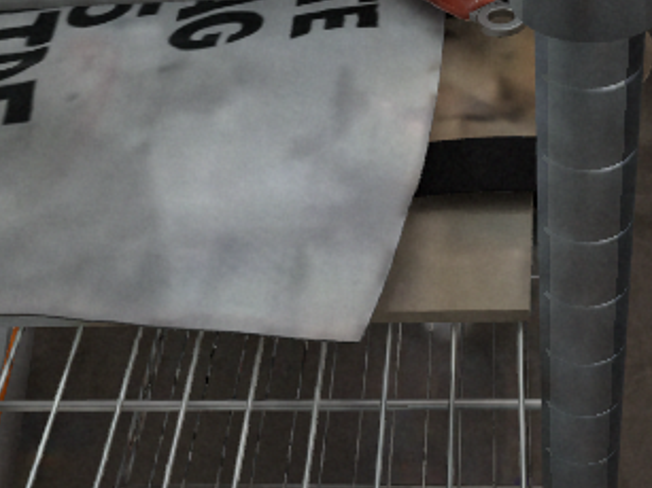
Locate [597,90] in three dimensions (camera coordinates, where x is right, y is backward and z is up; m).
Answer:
(0.062, -0.263, 0.035)

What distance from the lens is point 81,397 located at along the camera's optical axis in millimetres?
1442

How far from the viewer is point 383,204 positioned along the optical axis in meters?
0.557

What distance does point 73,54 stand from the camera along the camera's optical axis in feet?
2.210

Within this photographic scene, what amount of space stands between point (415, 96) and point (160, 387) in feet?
2.940

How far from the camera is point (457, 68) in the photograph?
647 millimetres

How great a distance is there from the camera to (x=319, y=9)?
676 millimetres

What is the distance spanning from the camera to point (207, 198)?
580 mm

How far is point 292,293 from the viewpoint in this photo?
0.525m

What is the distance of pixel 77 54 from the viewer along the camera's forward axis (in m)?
0.672

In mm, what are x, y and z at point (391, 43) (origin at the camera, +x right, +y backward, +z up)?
(37, -643, 112)

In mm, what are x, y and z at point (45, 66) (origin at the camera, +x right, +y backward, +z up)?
(-158, -664, 101)

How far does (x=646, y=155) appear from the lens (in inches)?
62.29
